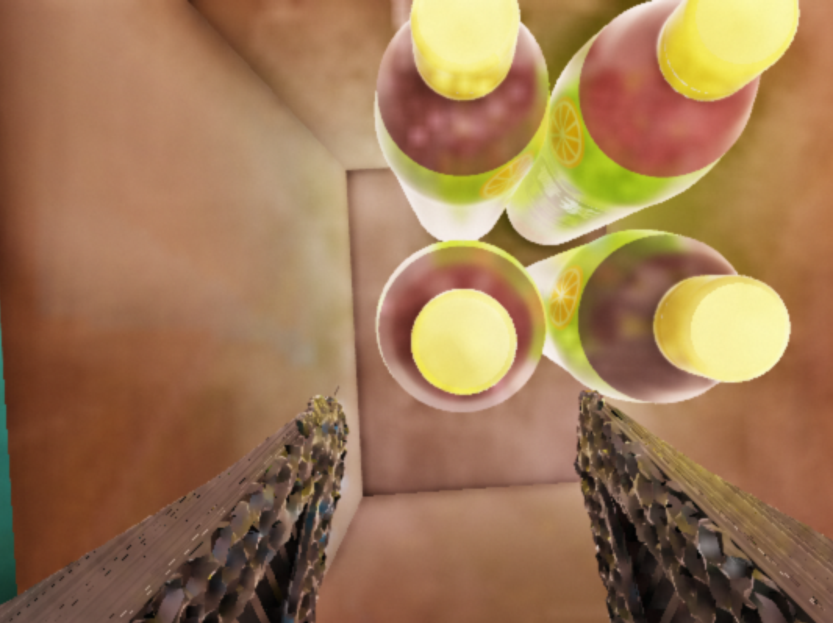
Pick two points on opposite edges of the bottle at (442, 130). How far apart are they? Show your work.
True span ≈ 6.7 cm
Endpoints: (376, 130), (546, 132)
Span in the image = √((546 − 376)² + (132 − 130)²) = 170 px
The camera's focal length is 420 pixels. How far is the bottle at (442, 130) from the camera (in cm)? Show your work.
Depth = focal length × true span / span in the image = 420 × 6.7 / 170 = 16.6 cm
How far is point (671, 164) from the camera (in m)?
0.151
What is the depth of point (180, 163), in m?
0.143
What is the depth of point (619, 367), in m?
0.150
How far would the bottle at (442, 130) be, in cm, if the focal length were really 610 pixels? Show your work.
Depth = focal length × true span / span in the image = 610 × 6.7 / 170 = 24.0 cm
